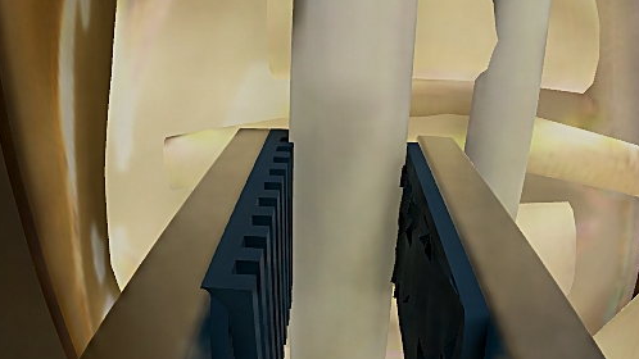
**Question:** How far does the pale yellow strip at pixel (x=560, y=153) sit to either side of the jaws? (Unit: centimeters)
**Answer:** 5.5 centimeters to the right

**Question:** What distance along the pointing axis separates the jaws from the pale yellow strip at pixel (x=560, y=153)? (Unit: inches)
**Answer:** 1.6 inches

